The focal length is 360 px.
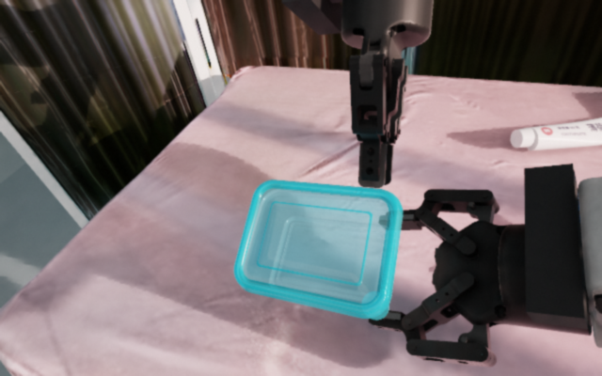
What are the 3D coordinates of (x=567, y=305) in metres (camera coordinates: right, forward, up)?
(0.136, 0.185, -0.060)

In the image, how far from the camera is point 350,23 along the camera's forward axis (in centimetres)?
29.3

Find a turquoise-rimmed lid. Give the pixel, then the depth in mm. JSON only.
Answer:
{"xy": [324, 238], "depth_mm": 315}

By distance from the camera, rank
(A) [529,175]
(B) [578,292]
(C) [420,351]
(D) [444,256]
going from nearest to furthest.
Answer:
(B) [578,292]
(A) [529,175]
(C) [420,351]
(D) [444,256]

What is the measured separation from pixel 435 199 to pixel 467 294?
0.294 feet

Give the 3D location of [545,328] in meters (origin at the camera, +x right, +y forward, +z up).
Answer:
(0.167, 0.249, -0.096)

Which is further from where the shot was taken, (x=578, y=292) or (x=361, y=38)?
(x=361, y=38)

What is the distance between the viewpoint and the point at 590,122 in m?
0.538

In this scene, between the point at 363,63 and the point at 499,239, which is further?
the point at 499,239

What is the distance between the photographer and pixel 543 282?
0.196 meters

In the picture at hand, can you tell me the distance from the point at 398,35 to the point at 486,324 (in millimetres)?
233

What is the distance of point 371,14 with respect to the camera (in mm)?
279

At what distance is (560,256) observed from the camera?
19.7cm

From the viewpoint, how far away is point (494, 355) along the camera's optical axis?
26.4 cm

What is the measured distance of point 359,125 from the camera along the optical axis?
280 mm

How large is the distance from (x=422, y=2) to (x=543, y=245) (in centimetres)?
19.6

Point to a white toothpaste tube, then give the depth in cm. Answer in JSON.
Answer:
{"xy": [557, 140], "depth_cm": 51.5}

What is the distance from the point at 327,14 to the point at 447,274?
0.249m

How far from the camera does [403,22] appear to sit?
0.906 feet
